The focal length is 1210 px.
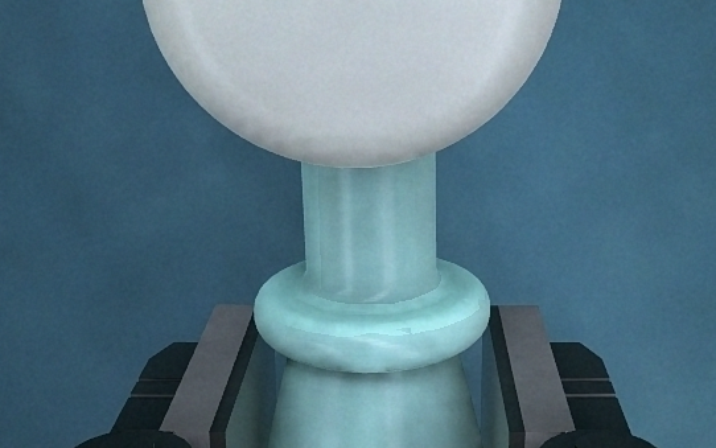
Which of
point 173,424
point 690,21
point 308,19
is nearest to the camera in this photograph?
point 308,19

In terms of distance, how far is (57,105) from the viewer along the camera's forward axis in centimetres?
22.4

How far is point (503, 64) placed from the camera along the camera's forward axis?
9.5 cm

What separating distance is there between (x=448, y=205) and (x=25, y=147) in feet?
0.258

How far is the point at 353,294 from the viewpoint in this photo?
132mm

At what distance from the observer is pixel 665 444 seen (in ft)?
0.742

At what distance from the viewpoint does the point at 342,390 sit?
134 millimetres

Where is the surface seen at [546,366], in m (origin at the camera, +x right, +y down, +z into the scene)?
(0.021, 0.016, 0.132)

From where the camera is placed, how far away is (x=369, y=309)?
0.432 ft

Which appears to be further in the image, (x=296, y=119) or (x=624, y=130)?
(x=624, y=130)

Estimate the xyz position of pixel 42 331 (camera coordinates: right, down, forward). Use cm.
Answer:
(-5.9, 2.0, 22.8)

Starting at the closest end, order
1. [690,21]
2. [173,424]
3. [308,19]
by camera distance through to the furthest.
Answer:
[308,19]
[173,424]
[690,21]

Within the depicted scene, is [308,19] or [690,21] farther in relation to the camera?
[690,21]

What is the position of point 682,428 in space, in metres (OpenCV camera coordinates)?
(0.061, 0.039, 0.226)

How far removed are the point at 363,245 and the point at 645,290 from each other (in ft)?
0.354

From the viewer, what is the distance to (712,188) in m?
0.221

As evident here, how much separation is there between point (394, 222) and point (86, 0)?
11.4 centimetres

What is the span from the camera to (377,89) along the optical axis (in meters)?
0.095

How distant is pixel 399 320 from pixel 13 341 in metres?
0.121

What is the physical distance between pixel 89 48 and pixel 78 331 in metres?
0.052

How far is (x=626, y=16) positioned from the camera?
0.719ft

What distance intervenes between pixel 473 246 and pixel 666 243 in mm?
36

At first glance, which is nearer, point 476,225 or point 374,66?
point 374,66
